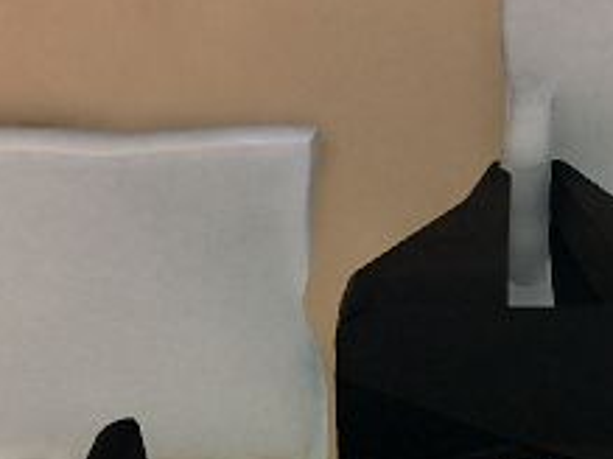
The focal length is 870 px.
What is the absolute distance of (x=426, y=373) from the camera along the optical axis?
3.78 inches

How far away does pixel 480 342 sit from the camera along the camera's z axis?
0.10 metres

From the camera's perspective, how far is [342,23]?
24.4cm

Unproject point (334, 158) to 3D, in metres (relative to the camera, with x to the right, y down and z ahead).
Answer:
(0.010, -0.023, 0.273)

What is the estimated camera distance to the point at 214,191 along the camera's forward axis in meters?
0.28

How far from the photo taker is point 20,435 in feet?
1.21

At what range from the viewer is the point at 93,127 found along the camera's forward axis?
29.3 centimetres

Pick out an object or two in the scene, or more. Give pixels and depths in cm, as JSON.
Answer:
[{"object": "folded towel", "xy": [60, 314], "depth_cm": 33.1}]

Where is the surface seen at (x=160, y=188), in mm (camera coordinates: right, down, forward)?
(-43, -14, 285)

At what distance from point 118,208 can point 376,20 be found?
10.6cm

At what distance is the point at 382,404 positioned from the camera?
96 millimetres

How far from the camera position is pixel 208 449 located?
36.3 centimetres
